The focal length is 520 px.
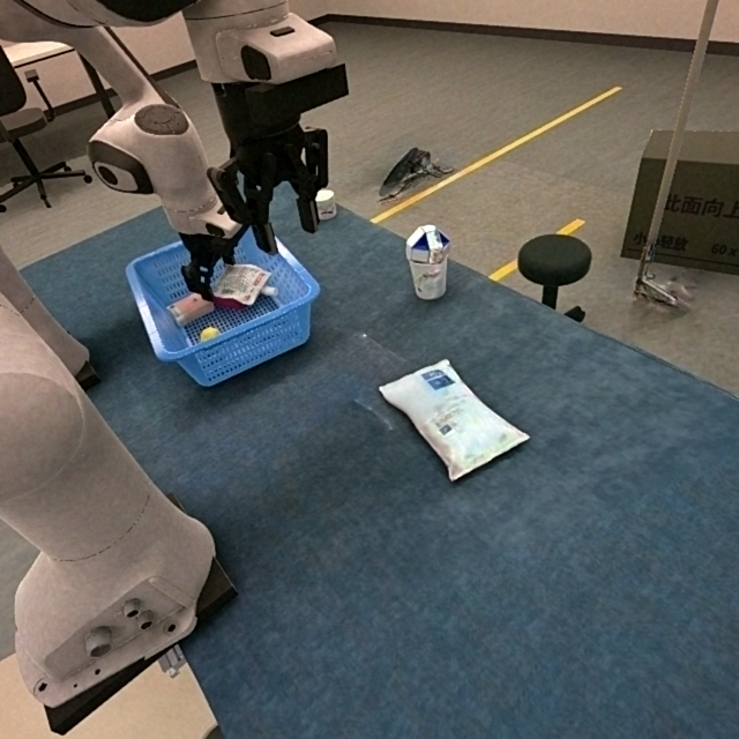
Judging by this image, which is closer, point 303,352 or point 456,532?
point 456,532

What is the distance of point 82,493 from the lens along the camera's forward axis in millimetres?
428

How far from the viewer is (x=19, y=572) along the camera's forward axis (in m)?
1.513

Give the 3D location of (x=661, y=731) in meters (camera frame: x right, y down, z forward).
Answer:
(0.251, 0.312, 0.447)

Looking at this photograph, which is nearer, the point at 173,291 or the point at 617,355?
the point at 617,355

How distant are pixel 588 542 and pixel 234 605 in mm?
400

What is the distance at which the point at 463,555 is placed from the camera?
0.584 meters

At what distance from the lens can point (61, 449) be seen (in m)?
0.333

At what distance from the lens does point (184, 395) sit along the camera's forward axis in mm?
845

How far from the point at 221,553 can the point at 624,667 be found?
447 mm

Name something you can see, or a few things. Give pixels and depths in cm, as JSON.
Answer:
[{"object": "pale pink box", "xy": [177, 311], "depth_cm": 97.8}, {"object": "blue basket", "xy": [162, 340], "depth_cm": 78.4}, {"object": "white cup", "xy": [427, 289], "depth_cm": 91.1}, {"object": "drink pouch", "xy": [226, 291], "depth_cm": 97.5}, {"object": "white wipes bag", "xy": [455, 408], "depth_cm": 70.8}]

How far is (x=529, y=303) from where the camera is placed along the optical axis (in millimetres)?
881

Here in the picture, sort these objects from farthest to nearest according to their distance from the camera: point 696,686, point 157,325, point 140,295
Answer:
point 140,295 > point 157,325 > point 696,686

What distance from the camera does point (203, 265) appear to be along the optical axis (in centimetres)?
91.3

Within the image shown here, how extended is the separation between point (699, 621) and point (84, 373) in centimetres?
92.5

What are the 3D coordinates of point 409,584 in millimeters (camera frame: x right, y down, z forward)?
(44, 237, 570)

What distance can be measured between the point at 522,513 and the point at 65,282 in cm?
110.1

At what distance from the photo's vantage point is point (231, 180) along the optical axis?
48.6 centimetres
